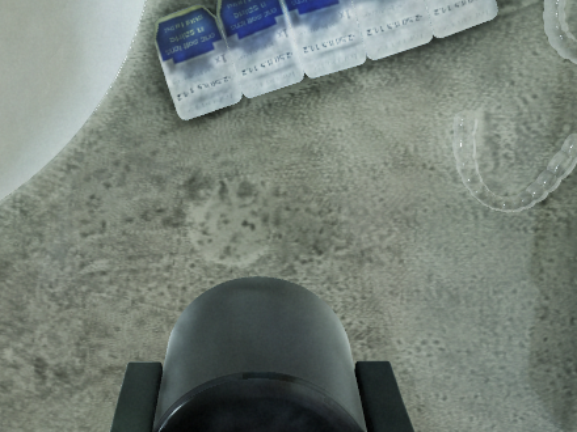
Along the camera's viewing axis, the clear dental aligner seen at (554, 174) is 35.8 centimetres out.
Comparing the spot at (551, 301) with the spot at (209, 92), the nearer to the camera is the spot at (209, 92).
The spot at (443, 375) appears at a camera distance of 39.2 centimetres.
